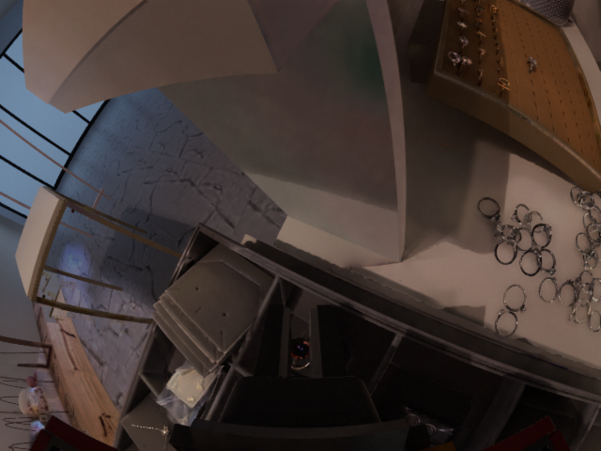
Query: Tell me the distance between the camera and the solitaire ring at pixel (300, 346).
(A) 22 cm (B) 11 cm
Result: B
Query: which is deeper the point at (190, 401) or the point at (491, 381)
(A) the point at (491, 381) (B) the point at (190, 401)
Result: B
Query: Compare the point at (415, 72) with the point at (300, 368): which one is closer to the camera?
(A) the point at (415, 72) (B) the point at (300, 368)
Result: B
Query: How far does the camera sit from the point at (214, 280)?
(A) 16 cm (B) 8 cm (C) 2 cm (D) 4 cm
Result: A
